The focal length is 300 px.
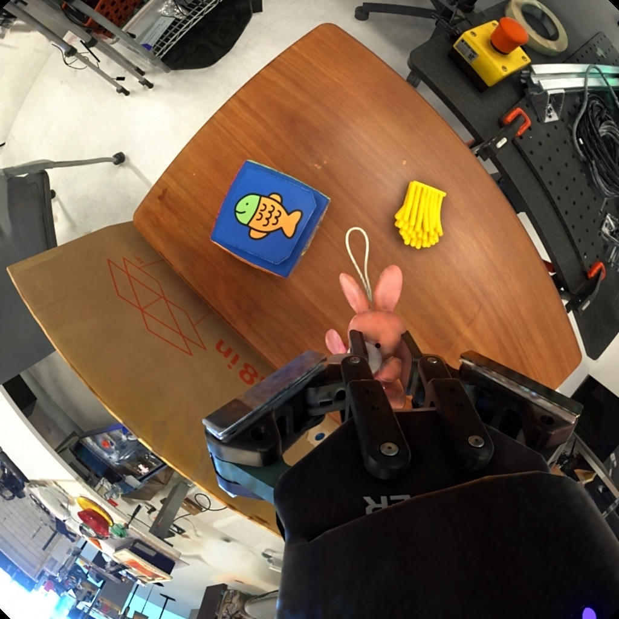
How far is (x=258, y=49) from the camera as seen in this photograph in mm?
825

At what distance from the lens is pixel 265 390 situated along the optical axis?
9.6cm

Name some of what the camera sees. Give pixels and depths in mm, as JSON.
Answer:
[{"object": "yellow toy", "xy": [421, 225], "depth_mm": 273}, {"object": "emergency stop box", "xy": [499, 46], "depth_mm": 193}, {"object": "pink soft toy", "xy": [378, 333], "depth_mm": 155}]

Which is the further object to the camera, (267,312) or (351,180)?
(267,312)

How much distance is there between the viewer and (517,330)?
31.7cm

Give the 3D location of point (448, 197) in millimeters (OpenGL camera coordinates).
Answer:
(149, 120, -280)

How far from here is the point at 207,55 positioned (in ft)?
2.566

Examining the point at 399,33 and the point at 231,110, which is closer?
the point at 231,110

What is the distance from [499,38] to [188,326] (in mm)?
503

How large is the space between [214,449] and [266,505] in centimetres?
22.4

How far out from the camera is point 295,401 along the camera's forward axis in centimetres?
11.5

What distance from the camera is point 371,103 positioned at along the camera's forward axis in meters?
0.256

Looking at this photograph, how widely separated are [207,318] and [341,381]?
0.289m

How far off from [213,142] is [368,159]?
169mm

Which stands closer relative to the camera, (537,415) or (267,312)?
(537,415)

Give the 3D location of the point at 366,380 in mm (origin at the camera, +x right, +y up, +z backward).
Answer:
(20, -25, -100)

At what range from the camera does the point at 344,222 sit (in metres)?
0.297

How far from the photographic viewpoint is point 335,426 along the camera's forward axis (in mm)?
416
